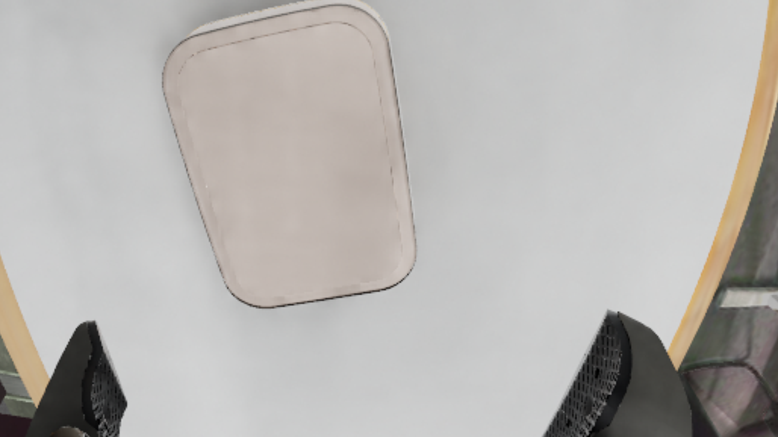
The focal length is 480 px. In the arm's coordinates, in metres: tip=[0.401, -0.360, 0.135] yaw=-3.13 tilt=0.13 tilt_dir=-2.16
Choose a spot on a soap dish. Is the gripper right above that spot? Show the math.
Soap dish: at (273, 115)
Spot straight below the gripper: (336, 199)
Gap right in the picture ~ -0.025 m
Gap up in the picture ~ 0.035 m
Picture right, in the arm's axes = (cos(yaw), sin(yaw)) = (cos(-3.13), sin(-3.13)) = (-1.000, -0.012)
Picture up, in the arm's axes = (-sin(yaw), cos(yaw)) = (0.012, -1.000)
Move = gap right * picture right + gap up * picture up = -0.025 * (-1.000, -0.012) + 0.035 * (0.012, -1.000) = (0.025, -0.035) m
Target = tip + move = (0.401, -0.360) + (0.025, -0.035) = (0.426, -0.395) m
Length of the move = sqrt(0.025**2 + (-0.035)**2) = 0.043 m
Lined up (within 0.02 m)? 0.043 >= 0.02, so no
